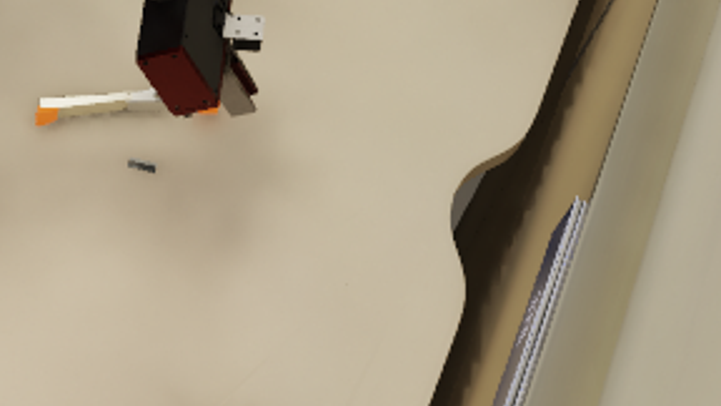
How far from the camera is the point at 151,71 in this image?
1.462 metres

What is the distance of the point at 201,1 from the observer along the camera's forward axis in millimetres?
1500

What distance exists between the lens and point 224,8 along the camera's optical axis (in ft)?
5.071

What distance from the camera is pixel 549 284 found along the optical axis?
136.3 cm

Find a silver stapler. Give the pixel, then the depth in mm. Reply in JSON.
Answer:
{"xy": [56, 109], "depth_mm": 1634}

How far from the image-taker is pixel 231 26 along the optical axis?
1.532 m

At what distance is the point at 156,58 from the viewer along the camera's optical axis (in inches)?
57.06

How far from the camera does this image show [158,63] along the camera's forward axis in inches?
57.25

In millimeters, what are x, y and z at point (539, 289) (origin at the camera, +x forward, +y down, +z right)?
(1385, 67, 138)

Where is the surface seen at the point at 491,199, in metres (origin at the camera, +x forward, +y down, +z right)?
(2.312, -0.005, 0.169)

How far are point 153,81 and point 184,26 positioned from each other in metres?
0.053

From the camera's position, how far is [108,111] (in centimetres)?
167.0

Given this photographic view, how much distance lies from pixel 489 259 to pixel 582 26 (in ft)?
1.161
